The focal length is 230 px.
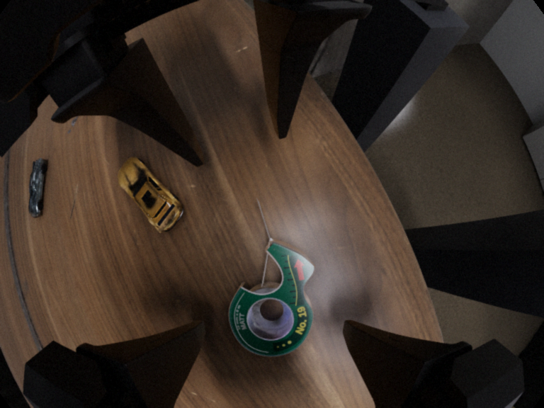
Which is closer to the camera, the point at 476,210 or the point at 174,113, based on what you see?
the point at 174,113

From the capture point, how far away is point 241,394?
14.6 cm

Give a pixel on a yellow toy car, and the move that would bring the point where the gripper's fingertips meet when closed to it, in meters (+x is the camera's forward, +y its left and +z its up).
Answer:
[168, 205], offset (0.035, 0.079, 0.074)

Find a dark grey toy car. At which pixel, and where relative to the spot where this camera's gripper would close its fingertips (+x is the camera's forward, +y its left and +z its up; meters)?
(37, 185), offset (0.049, 0.290, 0.098)

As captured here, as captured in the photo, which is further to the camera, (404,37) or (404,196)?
(404,196)

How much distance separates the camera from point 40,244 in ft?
0.575

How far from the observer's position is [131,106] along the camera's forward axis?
69 mm

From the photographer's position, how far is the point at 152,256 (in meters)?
0.168

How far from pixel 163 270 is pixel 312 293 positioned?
11.8 cm

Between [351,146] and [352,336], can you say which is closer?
[352,336]

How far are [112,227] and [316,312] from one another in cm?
19.0

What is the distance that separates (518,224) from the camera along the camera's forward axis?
25.2 cm

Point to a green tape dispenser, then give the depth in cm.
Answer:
[286,326], 14.5 cm

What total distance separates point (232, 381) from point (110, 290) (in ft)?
0.445

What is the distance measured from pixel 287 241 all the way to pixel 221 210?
5.5 centimetres

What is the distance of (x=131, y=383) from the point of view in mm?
54

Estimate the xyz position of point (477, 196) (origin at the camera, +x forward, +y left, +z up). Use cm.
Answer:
(100.2, -125.7, 4.6)

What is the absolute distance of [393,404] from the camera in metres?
0.060

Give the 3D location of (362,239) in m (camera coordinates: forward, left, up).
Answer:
(0.163, -0.068, -0.027)

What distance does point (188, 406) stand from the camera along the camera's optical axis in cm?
14.4
